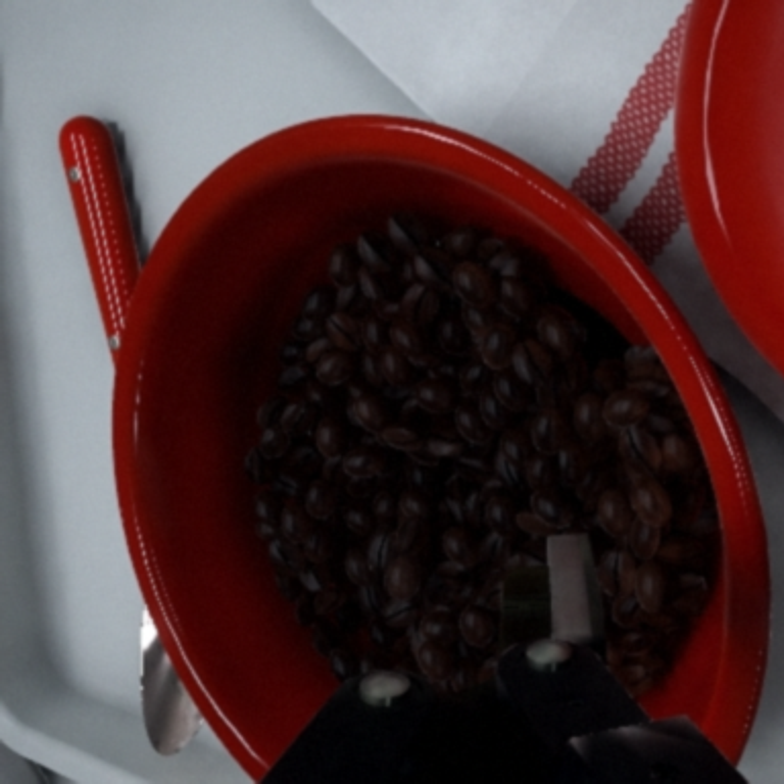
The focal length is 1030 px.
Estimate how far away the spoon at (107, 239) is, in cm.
29.4
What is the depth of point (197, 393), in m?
0.251
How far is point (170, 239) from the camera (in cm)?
22.3
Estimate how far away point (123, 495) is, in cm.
24.9
